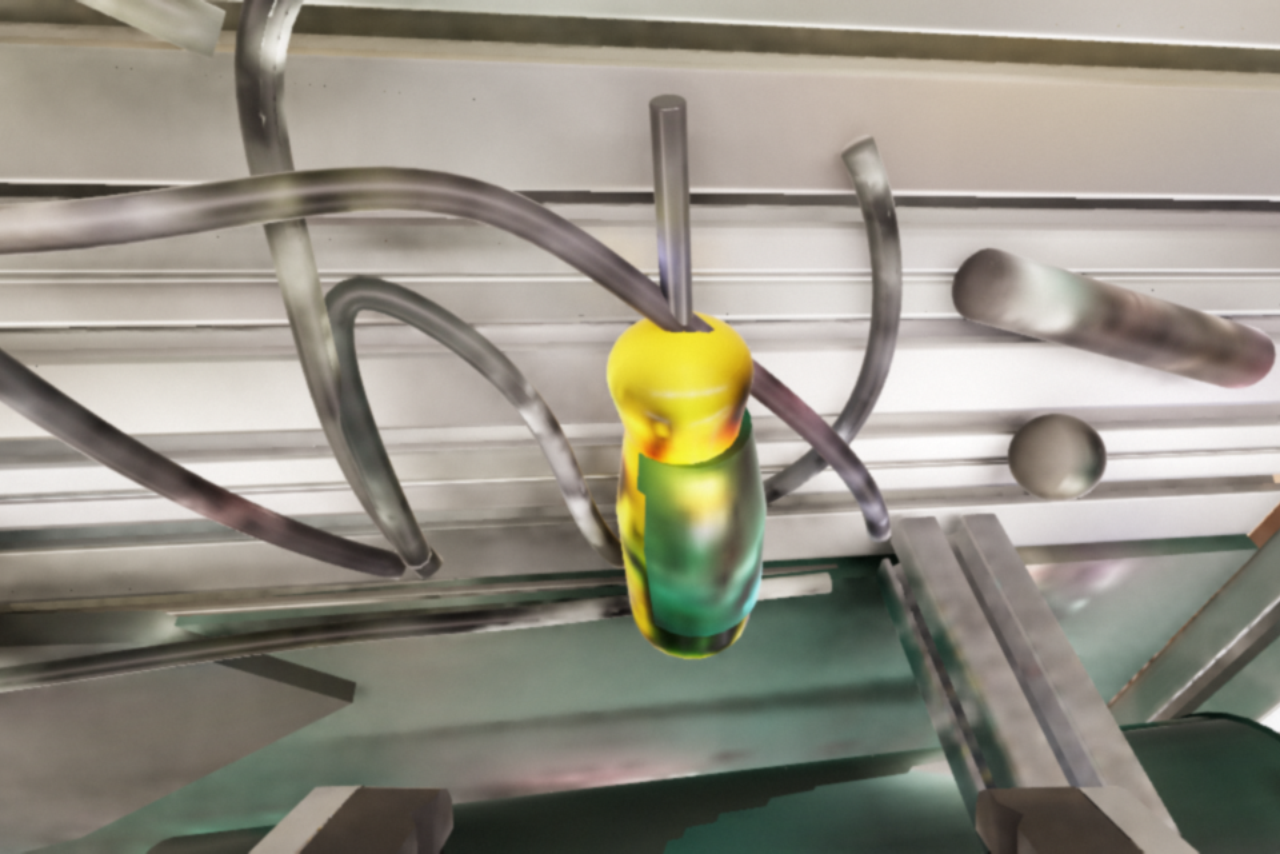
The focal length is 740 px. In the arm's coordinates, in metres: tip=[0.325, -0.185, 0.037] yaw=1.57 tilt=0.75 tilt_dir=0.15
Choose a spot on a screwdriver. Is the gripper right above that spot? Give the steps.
Screwdriver: at (703, 459)
Spot straight below the gripper: (644, 415)
Offset right in the picture ≈ 0.011 m
Offset up in the picture ≈ -0.014 m
Picture right, in the arm's axes = (cos(yaw), sin(yaw)) = (cos(1.57), sin(1.57)) = (0.001, 1.000)
Picture up, in the arm's axes = (-sin(yaw), cos(yaw)) = (-1.000, 0.001)
Move = offset right × picture right + offset up × picture up = 0.011 × (0.001, 1.000) + (-0.014) × (-1.000, 0.001) = (0.014, 0.011) m
New position = tip + move = (0.325, -0.185) + (0.014, 0.011) = (0.339, -0.174) m
Length of the move = √(0.014² + 0.011²) = 0.018 m
Lined up (within 0.02 m)? 0.018 < 0.02, so yes
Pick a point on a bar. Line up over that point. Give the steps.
Bar: at (1132, 336)
Spot straight below the gripper: (644, 415)
Offset right in the picture ≈ 0.108 m
Offset up in the picture ≈ -0.009 m (as if seen from straight overhead; perspective puts the point's pixel above the landing spot)
Picture right, in the arm's axes = (cos(yaw), sin(yaw)) = (cos(1.57), sin(1.57)) = (0.001, 1.000)
Picture up, in the arm's axes = (-sin(yaw), cos(yaw)) = (-1.000, 0.001)
Move = offset right × picture right + offset up × picture up = 0.108 × (0.001, 1.000) + (-0.009) × (-1.000, 0.001) = (0.009, 0.108) m
New position = tip + move = (0.325, -0.185) + (0.009, 0.108) = (0.334, -0.077) m
Length of the move = √(0.009² + 0.108²) = 0.108 m
Lined up to begin with (within 0.02 m)? 0.108 ≥ 0.02, so no
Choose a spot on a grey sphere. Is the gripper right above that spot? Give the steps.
Grey sphere: at (1043, 445)
Spot straight below the gripper: (644, 415)
Offset right in the picture ≈ 0.099 m
Offset up in the picture ≈ -0.042 m
Picture right, in the arm's axes = (cos(yaw), sin(yaw)) = (cos(1.57), sin(1.57)) = (0.001, 1.000)
Picture up, in the arm's axes = (-sin(yaw), cos(yaw)) = (-1.000, 0.001)
Move = offset right × picture right + offset up × picture up = 0.099 × (0.001, 1.000) + (-0.042) × (-1.000, 0.001) = (0.042, 0.099) m
New position = tip + move = (0.325, -0.185) + (0.042, 0.099) = (0.367, -0.086) m
Length of the move = √(0.042² + 0.099²) = 0.108 m
Lined up (within 0.02 m)? 0.108 ≥ 0.02, so no
